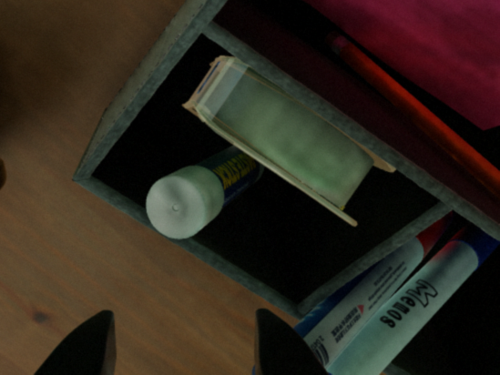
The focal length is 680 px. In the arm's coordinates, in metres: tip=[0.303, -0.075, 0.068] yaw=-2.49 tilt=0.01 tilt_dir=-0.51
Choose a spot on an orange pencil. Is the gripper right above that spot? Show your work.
Orange pencil: pixel (374, 78)
Where the gripper would land: (194, 234)
Error right in the image ≈ 0.067 m
Error up in the image ≈ 0.033 m
Image right, in the arm's axes = (cos(yaw), sin(yaw)) = (cos(-2.49), sin(-2.49)) = (-0.795, -0.606)
Image up, in the arm's axes = (-sin(yaw), cos(yaw)) = (0.606, -0.795)
Move = error right × image right + error up × image up = 0.067 × (-0.795, -0.606) + 0.033 × (0.606, -0.795) = (-0.033, -0.067) m
New position = tip + move = (0.303, -0.075) + (-0.033, -0.067) = (0.270, -0.142) m
Length of the move = √((-0.033)² + (-0.067)²) = 0.075 m
Lined up (within 0.02 m)? 0.075 ≥ 0.02, so no
